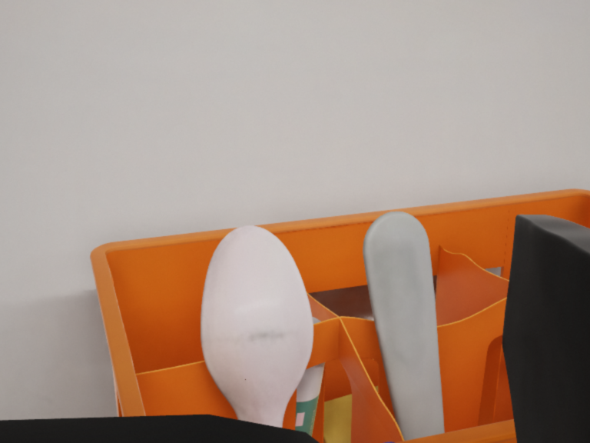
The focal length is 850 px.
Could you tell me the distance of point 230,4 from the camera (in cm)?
31.0

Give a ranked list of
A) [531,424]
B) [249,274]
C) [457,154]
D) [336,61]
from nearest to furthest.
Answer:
[531,424] < [249,274] < [336,61] < [457,154]

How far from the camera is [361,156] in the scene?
34.8 cm

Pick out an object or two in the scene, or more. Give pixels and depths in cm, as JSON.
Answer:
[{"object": "pink spoon", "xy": [246, 278], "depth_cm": 24.0}, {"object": "grey fork", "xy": [401, 257], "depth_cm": 25.0}]

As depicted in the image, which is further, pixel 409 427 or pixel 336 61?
pixel 336 61

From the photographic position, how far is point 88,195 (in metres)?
0.322

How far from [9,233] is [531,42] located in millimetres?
220

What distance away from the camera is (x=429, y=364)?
10.06 inches

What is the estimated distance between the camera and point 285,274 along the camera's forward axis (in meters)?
0.244

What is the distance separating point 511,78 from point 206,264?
151 millimetres

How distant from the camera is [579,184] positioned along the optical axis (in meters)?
0.384

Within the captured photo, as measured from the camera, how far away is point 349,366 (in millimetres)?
246

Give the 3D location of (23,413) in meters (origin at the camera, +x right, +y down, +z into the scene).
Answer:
(-0.111, 0.079, 0.348)

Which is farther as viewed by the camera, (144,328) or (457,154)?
(457,154)

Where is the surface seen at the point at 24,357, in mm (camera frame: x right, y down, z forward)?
(-108, 54, 339)

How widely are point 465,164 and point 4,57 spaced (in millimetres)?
189

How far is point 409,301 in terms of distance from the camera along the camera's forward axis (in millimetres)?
252

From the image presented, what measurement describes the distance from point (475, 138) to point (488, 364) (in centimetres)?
10.4
